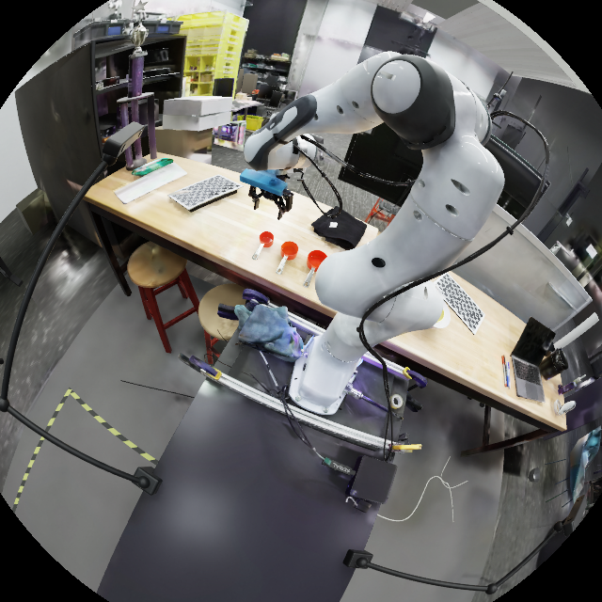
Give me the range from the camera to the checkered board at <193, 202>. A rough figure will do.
91cm
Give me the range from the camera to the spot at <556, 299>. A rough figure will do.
98cm
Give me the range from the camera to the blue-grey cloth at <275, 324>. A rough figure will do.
67cm
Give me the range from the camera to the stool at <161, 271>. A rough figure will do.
108cm
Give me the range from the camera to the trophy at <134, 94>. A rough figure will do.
73cm
